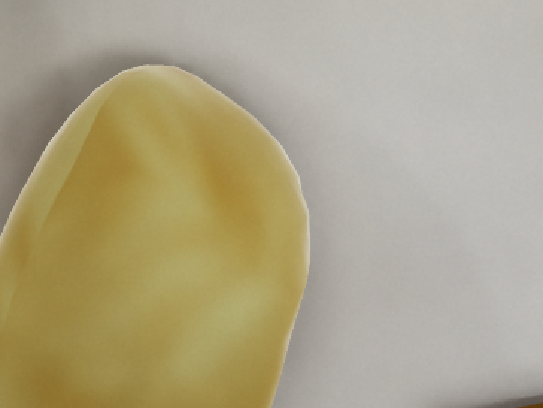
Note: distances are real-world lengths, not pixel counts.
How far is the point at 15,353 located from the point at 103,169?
1.9cm

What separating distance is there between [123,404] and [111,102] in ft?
0.100

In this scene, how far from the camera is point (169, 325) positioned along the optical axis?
120 mm

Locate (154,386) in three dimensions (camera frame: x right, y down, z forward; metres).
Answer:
(-0.011, 0.017, 0.120)

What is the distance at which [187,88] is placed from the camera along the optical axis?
5.40 inches

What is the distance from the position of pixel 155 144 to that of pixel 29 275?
1.9cm

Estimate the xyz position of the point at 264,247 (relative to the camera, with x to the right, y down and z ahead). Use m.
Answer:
(-0.001, 0.004, 0.129)

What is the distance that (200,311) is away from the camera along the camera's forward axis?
12.2 centimetres

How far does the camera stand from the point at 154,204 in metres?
0.123

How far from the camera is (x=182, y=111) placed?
13.2 centimetres

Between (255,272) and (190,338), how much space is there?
1.0 cm

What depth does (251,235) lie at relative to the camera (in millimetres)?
128

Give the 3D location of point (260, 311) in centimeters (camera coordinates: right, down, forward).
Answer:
(-0.1, 1.1, 12.7)

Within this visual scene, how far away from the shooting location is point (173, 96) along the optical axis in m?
0.133

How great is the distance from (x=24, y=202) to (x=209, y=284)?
0.78 inches

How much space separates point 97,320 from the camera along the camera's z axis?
118mm

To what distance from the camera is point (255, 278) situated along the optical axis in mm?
127
